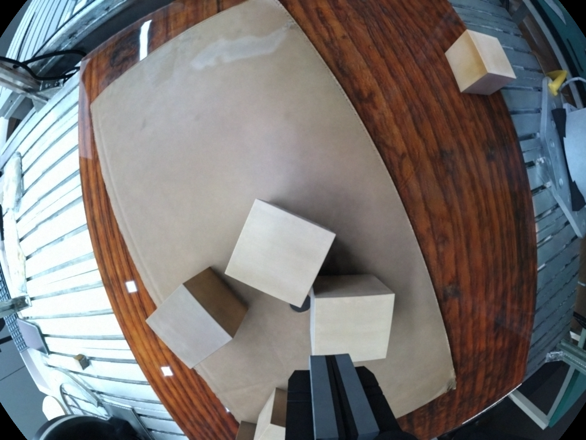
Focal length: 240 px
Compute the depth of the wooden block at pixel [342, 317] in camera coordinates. 16.1 centimetres
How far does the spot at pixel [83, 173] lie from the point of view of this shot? 23.3 centimetres
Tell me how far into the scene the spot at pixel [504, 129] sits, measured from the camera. 21.4 centimetres
